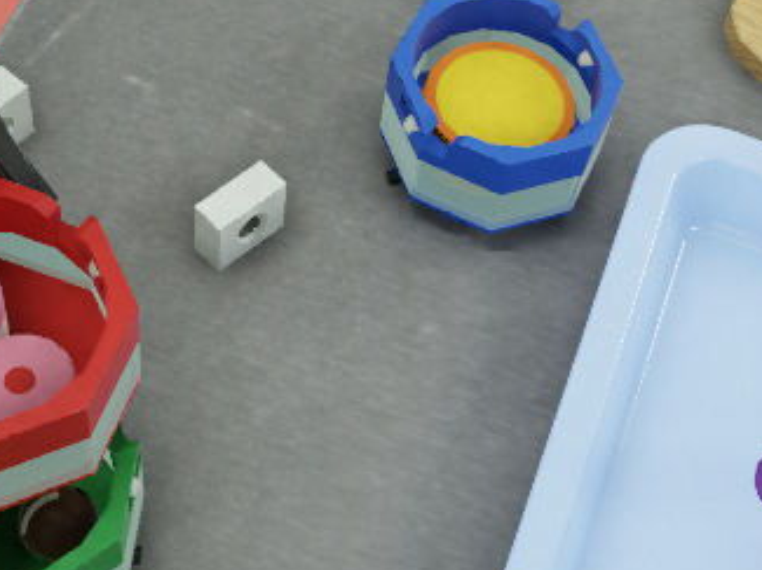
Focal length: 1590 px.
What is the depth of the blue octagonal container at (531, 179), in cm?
55.3
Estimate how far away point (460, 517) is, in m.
0.521
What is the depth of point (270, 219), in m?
0.556
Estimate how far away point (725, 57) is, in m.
0.646
